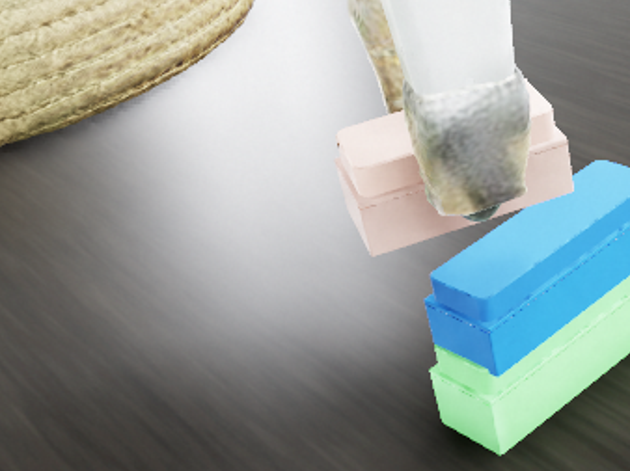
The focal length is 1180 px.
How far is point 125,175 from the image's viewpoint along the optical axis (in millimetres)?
400

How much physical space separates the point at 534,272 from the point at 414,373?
0.052 m

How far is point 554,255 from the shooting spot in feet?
0.768

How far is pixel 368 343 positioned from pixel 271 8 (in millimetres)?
250

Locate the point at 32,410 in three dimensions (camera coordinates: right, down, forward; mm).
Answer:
(-68, 43, 298)

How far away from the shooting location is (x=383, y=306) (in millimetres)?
300

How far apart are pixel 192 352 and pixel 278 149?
0.350 ft

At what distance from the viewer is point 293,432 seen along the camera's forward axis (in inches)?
10.44

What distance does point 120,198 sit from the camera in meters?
0.386

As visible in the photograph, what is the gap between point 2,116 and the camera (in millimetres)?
432

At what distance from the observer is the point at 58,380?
306mm

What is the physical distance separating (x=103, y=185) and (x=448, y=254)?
0.441ft

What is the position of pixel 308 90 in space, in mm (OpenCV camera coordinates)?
(-2, -51, 426)

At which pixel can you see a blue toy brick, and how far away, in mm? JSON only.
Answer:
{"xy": [548, 269], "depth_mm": 234}

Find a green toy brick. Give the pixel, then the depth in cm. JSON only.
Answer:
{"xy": [602, 343], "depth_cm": 25.2}

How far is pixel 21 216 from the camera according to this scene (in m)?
0.391
